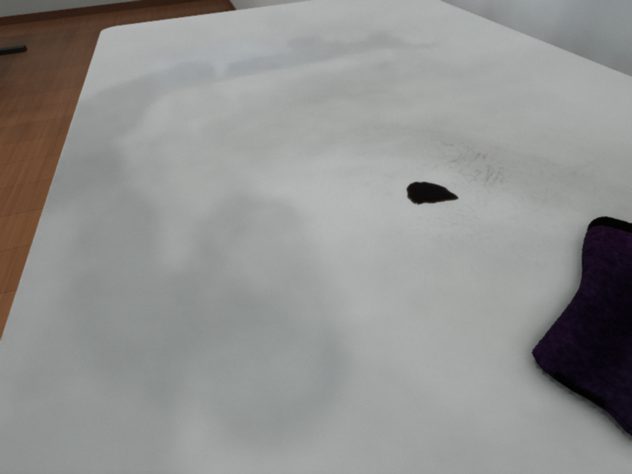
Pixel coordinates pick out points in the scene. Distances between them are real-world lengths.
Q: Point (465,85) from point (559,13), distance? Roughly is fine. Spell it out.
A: Twenty-two centimetres
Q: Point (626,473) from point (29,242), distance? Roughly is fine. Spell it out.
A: One hundred seventy-one centimetres
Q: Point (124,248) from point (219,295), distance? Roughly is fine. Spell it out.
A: Eight centimetres
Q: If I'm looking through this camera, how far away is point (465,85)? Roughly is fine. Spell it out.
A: Forty-four centimetres
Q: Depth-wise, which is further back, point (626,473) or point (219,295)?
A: Point (219,295)
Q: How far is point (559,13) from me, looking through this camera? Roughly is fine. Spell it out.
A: Fifty-two centimetres
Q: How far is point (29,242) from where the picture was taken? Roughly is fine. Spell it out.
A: One hundred forty-one centimetres
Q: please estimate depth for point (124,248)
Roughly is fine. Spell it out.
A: Twenty-seven centimetres
